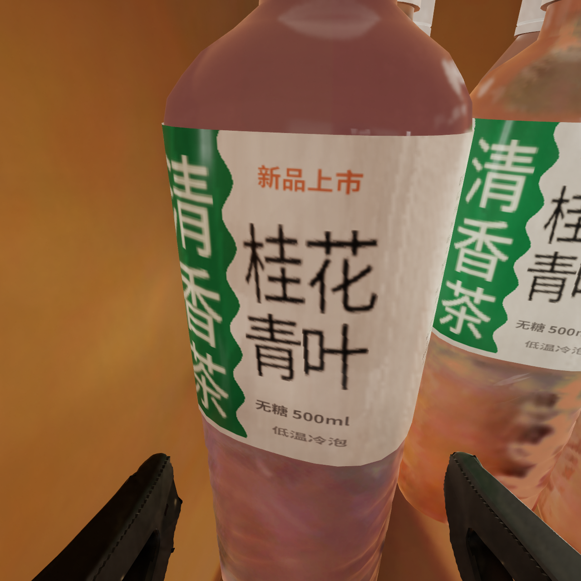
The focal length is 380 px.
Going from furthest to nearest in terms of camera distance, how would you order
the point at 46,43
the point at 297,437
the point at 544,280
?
the point at 544,280 → the point at 297,437 → the point at 46,43

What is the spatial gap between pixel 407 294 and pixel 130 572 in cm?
7.6

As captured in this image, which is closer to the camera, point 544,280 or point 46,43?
point 46,43

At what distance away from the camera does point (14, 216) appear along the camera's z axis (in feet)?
0.197

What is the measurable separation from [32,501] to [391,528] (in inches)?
6.14

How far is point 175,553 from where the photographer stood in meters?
0.119

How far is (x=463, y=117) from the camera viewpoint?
2.33 inches

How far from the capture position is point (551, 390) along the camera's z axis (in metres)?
0.120

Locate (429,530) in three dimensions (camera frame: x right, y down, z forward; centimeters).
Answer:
(6.3, 10.9, 17.2)

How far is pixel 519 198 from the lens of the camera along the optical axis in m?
0.099

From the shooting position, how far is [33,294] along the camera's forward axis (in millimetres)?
65

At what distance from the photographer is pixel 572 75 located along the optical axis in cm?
8.9

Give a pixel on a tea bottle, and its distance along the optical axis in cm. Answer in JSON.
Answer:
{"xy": [277, 235], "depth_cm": 6.3}

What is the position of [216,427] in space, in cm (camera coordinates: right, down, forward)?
(-1.8, 3.3, 9.3)

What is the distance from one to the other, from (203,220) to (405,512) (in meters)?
0.177

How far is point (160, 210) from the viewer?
93 millimetres

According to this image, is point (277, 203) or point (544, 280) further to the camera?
point (544, 280)

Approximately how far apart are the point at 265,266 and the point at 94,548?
5.2 cm
